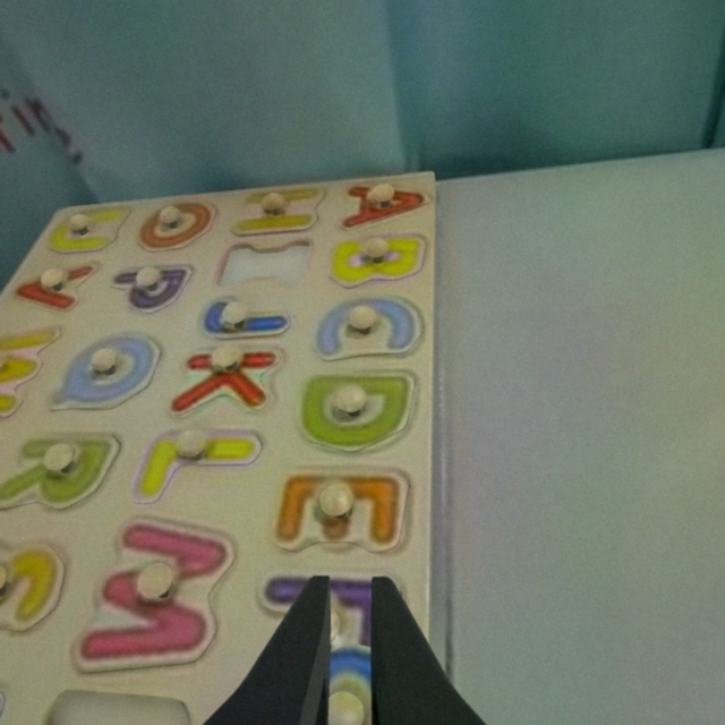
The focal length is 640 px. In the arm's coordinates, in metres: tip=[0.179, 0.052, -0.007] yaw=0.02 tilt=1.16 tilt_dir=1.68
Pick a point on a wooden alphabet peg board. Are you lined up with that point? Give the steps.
Wooden alphabet peg board: pixel (50, 696)
Spot straight below the gripper: (407, 711)
Error right in the image ≈ -0.102 m
Error up in the image ≈ 0.010 m
Image right, in the arm's axes = (cos(yaw), sin(yaw)) = (cos(0.02), sin(0.02)) = (1.000, 0.020)
Image up, in the arm's axes = (-sin(yaw), cos(yaw)) = (-0.020, 1.000)
Move = error right * image right + error up * image up = -0.102 * (1.000, 0.020) + 0.010 * (-0.020, 1.000) = (-0.102, 0.008) m
Target = tip + move = (0.179, 0.052) + (-0.102, 0.008) = (0.077, 0.060) m
Length of the move = sqrt((-0.102)^2 + 0.008^2) = 0.102 m
Lined up (within 0.02 m)? 0.102 >= 0.02, so no
